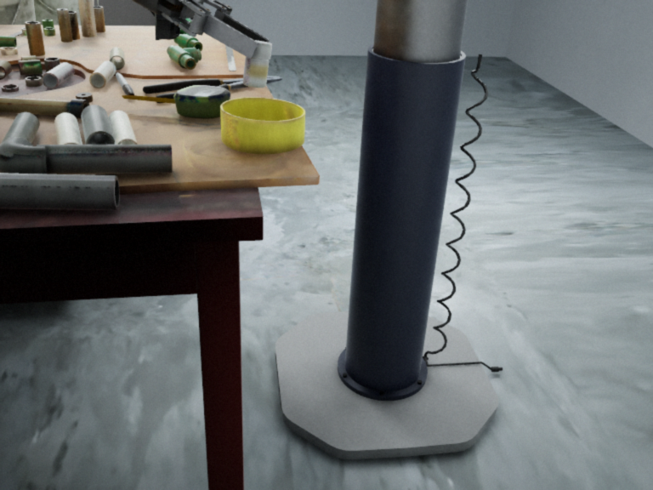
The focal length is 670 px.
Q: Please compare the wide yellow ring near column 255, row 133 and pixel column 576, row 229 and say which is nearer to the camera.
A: The wide yellow ring near column 255, row 133.
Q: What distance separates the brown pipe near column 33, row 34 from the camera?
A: 1.16 metres.
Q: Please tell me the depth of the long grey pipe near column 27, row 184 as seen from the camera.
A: 0.67 metres.
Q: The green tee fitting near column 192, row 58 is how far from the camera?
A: 1.13 metres.
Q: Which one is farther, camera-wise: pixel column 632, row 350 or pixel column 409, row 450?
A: Pixel column 632, row 350.
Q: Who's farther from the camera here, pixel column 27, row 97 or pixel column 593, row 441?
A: Pixel column 593, row 441.
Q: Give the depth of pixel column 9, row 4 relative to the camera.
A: 1.45 metres.
